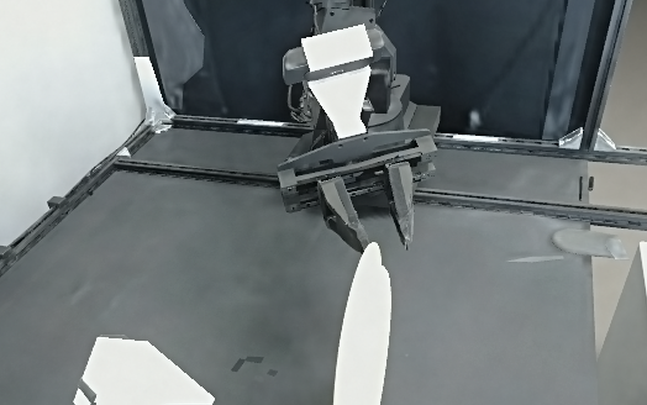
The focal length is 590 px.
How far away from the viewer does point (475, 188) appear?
87.3 centimetres

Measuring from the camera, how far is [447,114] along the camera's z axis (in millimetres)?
1071

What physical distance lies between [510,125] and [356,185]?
50.5cm

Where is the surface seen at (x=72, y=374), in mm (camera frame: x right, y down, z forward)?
(-275, 189, 611)

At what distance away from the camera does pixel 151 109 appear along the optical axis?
3.589 feet

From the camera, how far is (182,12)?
1013 millimetres

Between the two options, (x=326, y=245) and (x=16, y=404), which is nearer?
(x=16, y=404)

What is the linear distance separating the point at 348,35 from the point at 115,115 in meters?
0.653

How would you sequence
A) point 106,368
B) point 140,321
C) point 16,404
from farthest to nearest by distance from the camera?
point 140,321 → point 16,404 → point 106,368

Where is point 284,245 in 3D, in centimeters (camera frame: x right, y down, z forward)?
(-5.4, 5.9, 78.5)

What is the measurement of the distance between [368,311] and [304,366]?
0.808 ft

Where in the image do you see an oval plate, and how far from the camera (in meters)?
(375,308), 0.398 meters

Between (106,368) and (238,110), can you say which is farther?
(238,110)

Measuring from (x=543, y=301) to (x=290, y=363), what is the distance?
0.969ft

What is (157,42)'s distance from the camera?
105.7 centimetres

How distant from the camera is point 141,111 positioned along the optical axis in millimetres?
1119

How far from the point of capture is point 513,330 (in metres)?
0.635

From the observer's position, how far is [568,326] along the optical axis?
63.6 centimetres
